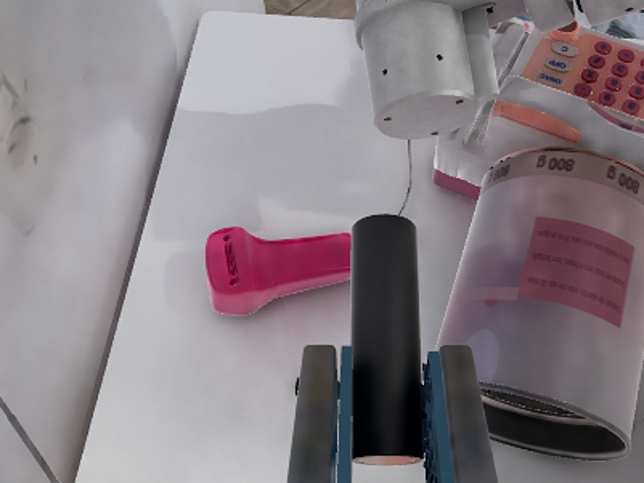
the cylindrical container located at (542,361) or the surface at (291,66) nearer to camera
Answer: the cylindrical container located at (542,361)
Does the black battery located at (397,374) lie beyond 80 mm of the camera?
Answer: yes
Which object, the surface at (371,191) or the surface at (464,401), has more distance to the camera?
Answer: the surface at (371,191)
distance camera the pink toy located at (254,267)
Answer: 519 mm
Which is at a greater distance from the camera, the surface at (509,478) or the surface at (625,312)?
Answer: the surface at (509,478)
